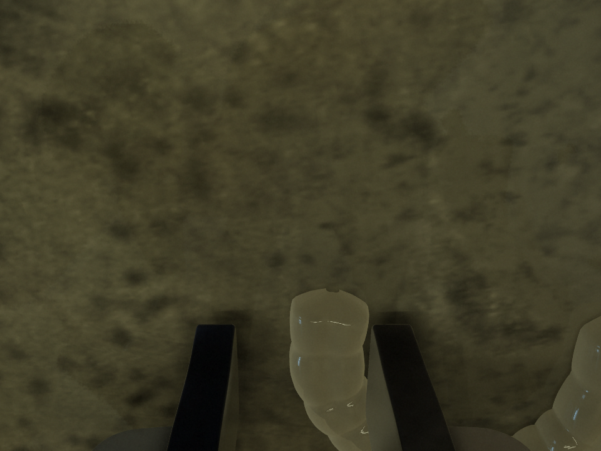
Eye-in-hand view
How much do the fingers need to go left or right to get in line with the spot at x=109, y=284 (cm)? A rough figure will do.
I'd say 4 centimeters to the left.
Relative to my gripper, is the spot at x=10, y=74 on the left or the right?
I'm going with left.
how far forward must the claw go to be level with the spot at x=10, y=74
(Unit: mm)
Estimated 8 millimeters.
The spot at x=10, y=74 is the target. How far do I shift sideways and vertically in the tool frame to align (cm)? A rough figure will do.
You'd move 5 centimeters to the left and 5 centimeters up.
